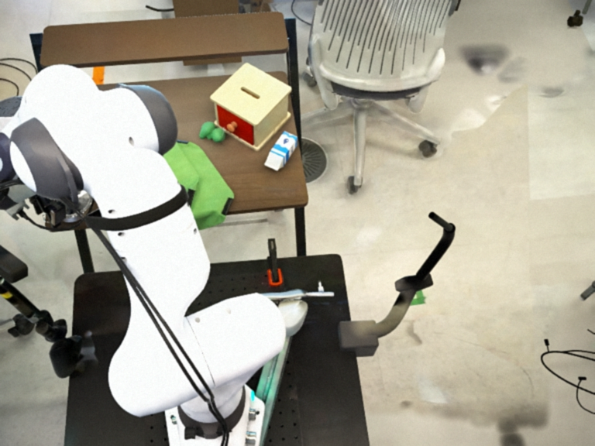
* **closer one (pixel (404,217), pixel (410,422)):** pixel (410,422)
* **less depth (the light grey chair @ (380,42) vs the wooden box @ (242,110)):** the wooden box
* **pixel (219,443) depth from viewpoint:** 3.3 feet
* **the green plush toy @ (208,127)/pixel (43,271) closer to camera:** the green plush toy @ (208,127)
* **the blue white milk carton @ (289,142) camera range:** 4.9 feet
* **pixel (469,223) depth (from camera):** 7.5 feet
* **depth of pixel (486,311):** 6.9 feet
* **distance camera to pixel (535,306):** 6.9 feet
